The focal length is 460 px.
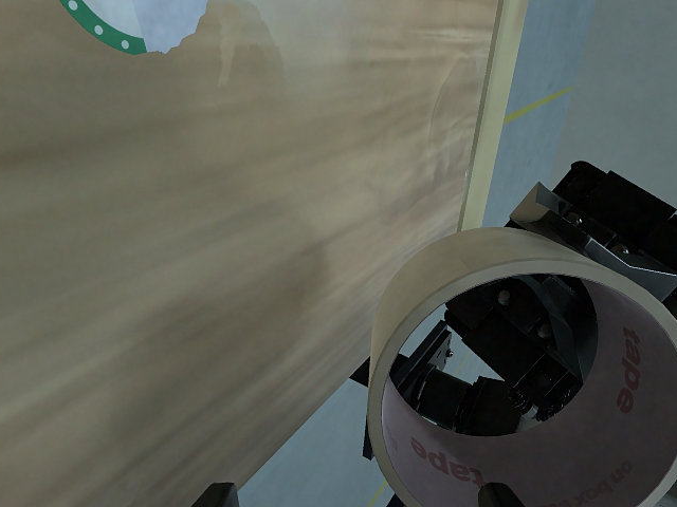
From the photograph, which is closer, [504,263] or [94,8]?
[504,263]

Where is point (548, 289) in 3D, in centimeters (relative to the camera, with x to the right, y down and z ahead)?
(6.3, 1.1, 13.3)

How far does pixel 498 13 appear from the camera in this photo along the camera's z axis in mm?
558

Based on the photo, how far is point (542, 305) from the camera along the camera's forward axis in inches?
7.19

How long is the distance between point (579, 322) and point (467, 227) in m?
0.58

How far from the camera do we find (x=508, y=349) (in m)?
0.20

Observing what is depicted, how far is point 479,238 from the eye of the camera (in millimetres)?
135

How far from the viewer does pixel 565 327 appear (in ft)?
0.51

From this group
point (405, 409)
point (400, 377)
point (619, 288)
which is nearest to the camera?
point (619, 288)

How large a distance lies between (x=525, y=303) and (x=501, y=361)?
3.5cm

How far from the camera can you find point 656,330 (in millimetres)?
110

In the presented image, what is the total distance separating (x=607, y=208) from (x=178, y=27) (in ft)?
0.65

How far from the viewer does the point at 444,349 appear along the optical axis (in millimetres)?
646

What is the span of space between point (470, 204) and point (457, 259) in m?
0.60

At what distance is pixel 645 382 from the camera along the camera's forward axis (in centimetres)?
12.6

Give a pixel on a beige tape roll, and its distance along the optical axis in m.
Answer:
(647, 424), 0.124 m

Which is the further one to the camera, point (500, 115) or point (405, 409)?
point (500, 115)

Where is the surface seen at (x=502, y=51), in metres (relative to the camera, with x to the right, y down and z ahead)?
(0.223, -0.273, 0.604)
